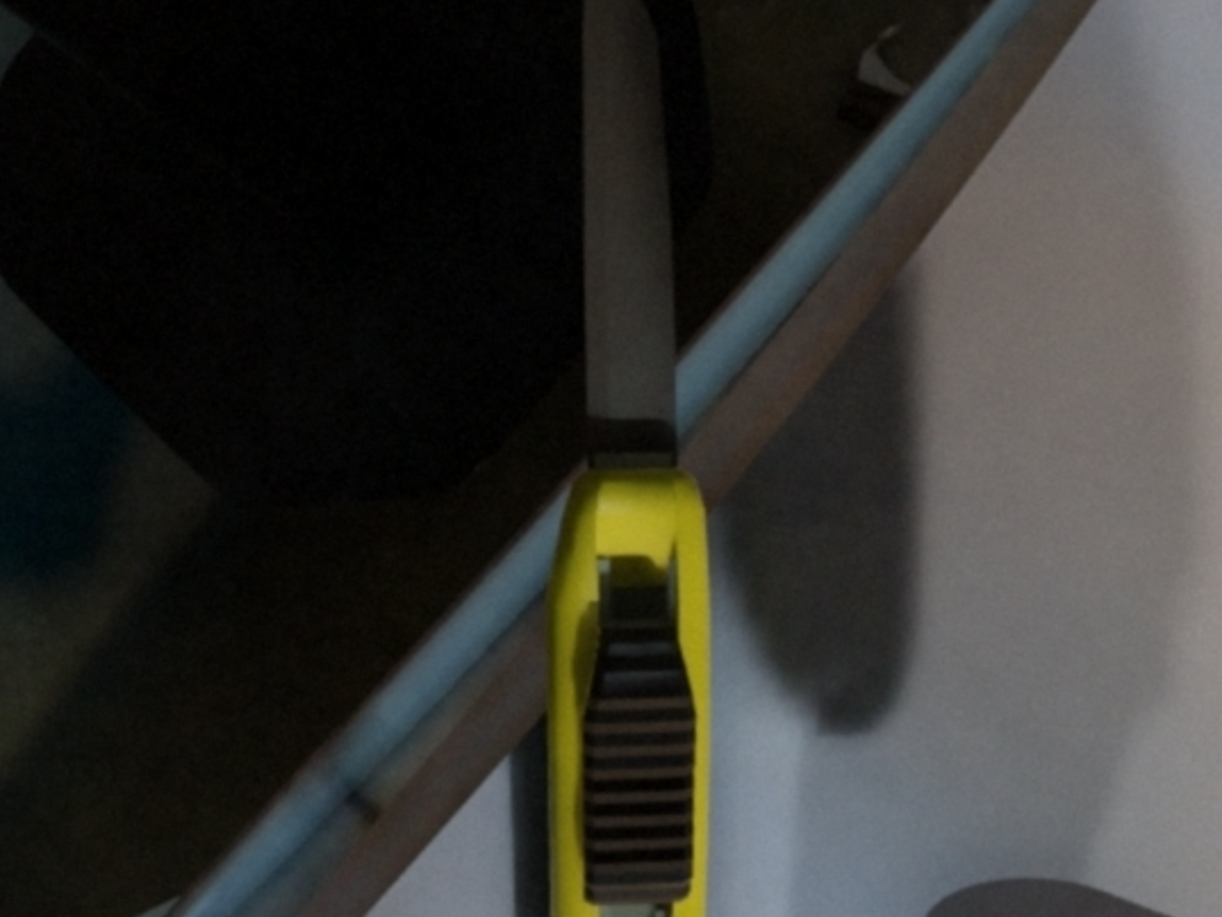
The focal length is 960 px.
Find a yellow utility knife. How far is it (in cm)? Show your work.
Pixel: (629, 731)
Opposite edges: (546, 609), (709, 616)
Apparent size = √((709 − 546)² + (616 − 609)²) = 163 px
Actual size ≈ 1.5 cm
Depth = focal length × actual size / apparent size = 960 × 1.5 / 163 = 8.8 cm
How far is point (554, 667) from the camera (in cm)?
8.7
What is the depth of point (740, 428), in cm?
11.5
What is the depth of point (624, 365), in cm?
8.9
